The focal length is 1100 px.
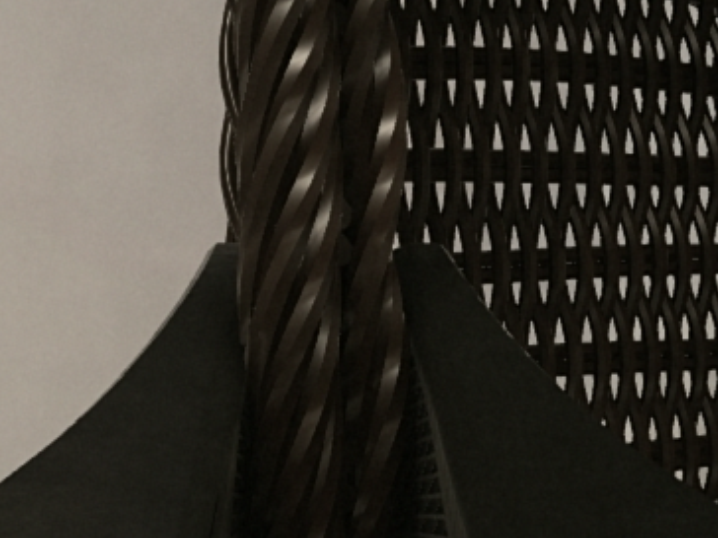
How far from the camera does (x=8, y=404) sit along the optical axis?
386mm

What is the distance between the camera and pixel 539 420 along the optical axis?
3.41 inches

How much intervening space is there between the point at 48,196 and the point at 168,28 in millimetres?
75

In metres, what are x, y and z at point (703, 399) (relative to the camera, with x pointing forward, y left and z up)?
(0.239, -0.073, -0.028)

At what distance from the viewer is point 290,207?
0.315 ft

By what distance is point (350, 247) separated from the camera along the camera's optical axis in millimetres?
102

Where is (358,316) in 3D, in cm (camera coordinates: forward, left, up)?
(9.9, 0.0, -0.4)

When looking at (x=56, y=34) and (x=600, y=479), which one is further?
(x=56, y=34)

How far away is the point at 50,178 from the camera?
1.250 ft

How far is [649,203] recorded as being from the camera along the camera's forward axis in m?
0.238

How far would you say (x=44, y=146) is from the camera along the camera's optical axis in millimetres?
378

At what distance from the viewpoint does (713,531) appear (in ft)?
0.232

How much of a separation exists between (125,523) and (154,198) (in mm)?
338

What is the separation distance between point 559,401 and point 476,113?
5.42 inches

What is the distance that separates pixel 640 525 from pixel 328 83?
4.8 cm

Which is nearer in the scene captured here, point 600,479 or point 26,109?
point 600,479

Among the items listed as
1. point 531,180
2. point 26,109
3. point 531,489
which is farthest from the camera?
point 26,109
